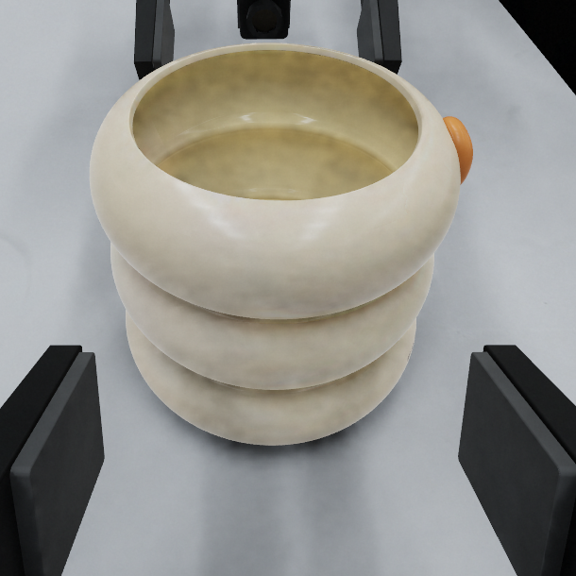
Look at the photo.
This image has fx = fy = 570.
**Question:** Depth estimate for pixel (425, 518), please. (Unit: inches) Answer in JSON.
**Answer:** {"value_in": 7.1}

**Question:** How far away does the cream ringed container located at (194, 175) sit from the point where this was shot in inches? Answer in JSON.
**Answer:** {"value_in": 8.4}

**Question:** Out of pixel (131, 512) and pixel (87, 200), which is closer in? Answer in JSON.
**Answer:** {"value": "pixel (131, 512)"}

